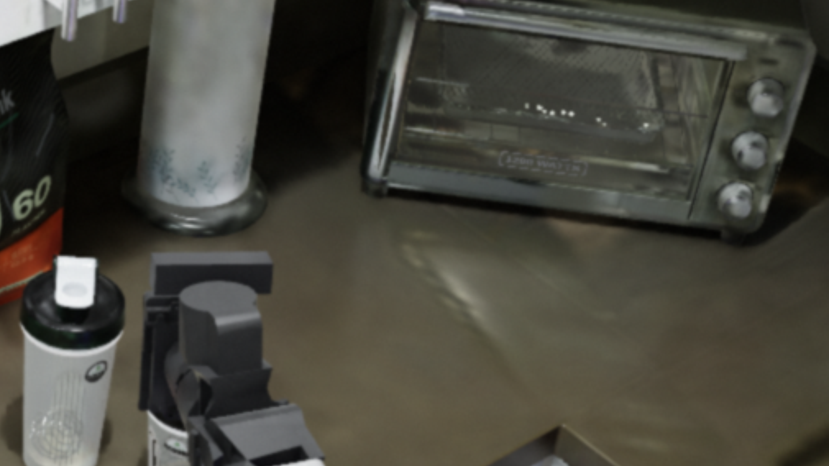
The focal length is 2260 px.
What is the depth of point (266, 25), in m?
2.329
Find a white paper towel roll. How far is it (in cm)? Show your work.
Location: (179, 166)
Endpoints: (148, 66), (262, 81)
Apparent span = √((262 − 148)² + (81 − 66)²) = 115 px
True span ≈ 12.1 cm
Depth = focal length × true span ÷ apparent span = 2260 × 12.1 ÷ 115 = 237.8 cm
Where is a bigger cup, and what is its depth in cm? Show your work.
Location: (73, 399)
Endpoints: (23, 401), (106, 405)
Apparent span = √((106 − 23)² + (405 − 401)²) = 83 px
True span ≈ 7.7 cm
Depth = focal length × true span ÷ apparent span = 2260 × 7.7 ÷ 83 = 209.7 cm
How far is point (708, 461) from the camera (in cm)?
224.8
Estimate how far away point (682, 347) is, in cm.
238.3
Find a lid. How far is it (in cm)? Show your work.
Location: (89, 307)
Endpoints: (21, 298), (124, 309)
Apparent span = √((124 − 21)² + (309 − 298)²) = 104 px
True span ≈ 9.3 cm
Depth = focal length × true span ÷ apparent span = 2260 × 9.3 ÷ 104 = 202.1 cm
